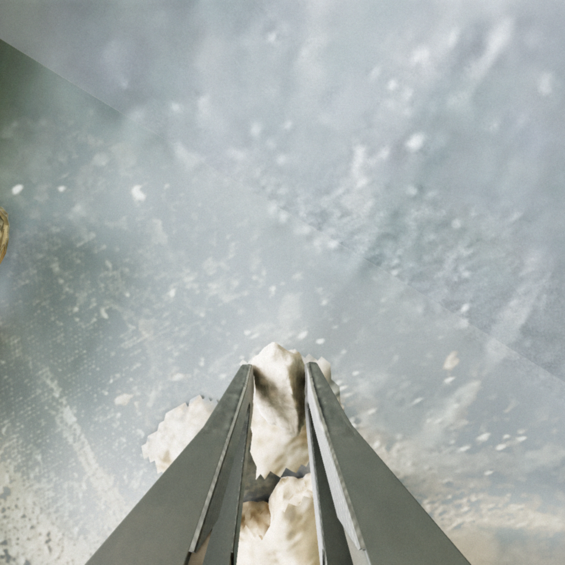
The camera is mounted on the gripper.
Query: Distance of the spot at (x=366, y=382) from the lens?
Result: 14.7 cm
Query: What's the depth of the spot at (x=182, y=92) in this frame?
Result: 13.5 cm
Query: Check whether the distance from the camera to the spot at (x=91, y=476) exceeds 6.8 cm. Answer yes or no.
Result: Yes
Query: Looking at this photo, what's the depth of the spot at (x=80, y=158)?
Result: 13.9 cm
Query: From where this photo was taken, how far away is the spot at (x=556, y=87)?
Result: 13.1 cm
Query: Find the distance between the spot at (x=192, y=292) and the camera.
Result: 14.5 cm
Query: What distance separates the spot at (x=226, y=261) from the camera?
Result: 14.2 cm
